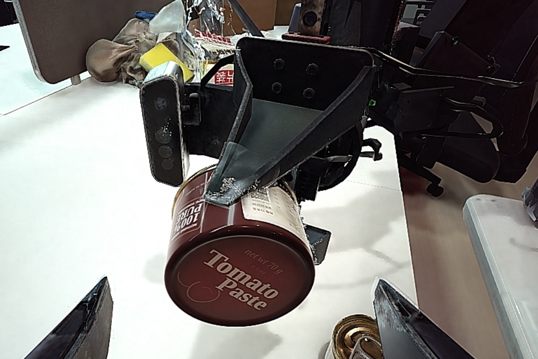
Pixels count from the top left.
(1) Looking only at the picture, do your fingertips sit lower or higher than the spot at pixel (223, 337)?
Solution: Higher
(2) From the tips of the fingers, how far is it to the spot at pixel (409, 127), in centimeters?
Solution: About 20.6 cm
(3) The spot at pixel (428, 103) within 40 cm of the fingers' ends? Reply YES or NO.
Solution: YES
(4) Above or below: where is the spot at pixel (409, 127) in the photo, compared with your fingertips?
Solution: Above
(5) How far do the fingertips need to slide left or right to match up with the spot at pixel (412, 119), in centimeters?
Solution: Right by 13.1 cm
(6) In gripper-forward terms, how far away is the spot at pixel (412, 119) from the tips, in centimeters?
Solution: About 15.7 cm
